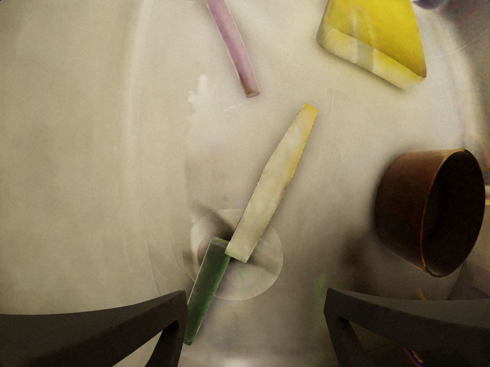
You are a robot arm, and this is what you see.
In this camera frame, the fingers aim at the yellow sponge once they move up.
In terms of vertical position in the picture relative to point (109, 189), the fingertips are further down.
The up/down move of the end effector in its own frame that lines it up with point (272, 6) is 18.2 cm up.
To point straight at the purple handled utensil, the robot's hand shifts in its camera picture up.
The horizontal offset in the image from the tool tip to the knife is 1.4 cm right.
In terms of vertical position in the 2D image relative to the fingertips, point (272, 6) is further up.
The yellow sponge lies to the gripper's right.
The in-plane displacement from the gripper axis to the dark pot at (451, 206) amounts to 15.2 cm right and 3.4 cm up.
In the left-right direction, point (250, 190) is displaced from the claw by 0.2 cm left.
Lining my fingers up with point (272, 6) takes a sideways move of 1.5 cm right.
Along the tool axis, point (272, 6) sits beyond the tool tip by 4.7 cm.
